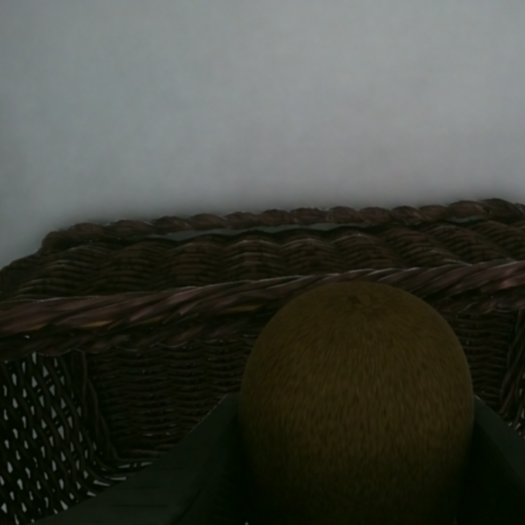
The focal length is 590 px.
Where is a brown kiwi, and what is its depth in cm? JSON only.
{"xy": [333, 398], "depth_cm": 10.9}
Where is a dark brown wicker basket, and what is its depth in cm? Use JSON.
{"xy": [476, 254], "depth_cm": 22.0}
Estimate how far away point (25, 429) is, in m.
0.26
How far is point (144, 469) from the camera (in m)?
0.11
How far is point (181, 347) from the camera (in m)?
0.29
